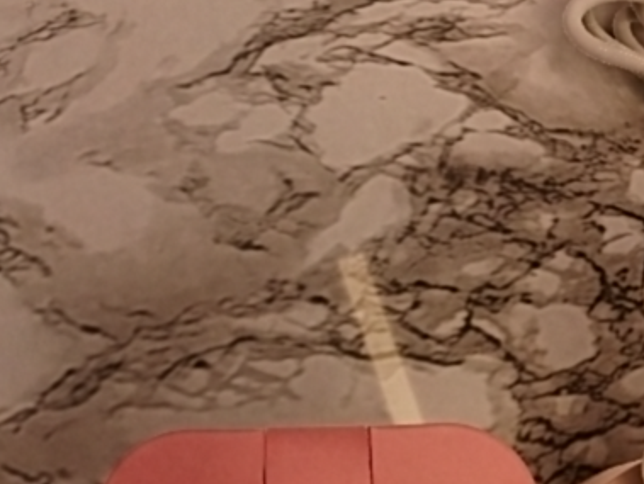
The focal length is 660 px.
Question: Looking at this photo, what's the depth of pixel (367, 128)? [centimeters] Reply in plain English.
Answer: Maybe 22.6 centimetres.

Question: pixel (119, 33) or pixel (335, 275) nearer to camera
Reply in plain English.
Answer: Pixel (335, 275), it seems.

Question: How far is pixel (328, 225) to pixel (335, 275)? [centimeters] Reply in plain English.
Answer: I'd say 1.7 centimetres.

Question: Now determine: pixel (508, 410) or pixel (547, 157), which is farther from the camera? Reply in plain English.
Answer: Pixel (547, 157) is deeper.

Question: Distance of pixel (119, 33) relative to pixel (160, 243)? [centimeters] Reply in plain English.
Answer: Best guess: 9.6 centimetres.

